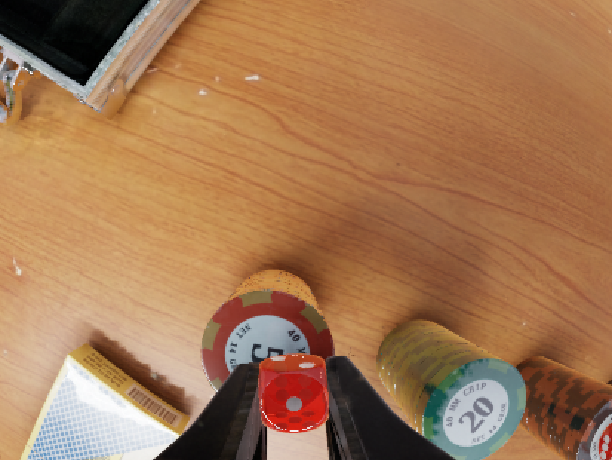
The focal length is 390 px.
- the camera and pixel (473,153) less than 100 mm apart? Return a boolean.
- false
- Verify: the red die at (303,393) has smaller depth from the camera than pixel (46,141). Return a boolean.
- true
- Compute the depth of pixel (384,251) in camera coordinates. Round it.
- 18 cm from the camera.
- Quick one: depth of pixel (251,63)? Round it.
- 18 cm or so.
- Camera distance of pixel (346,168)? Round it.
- Approximately 18 cm.
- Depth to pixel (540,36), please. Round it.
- Estimated at 19 cm.
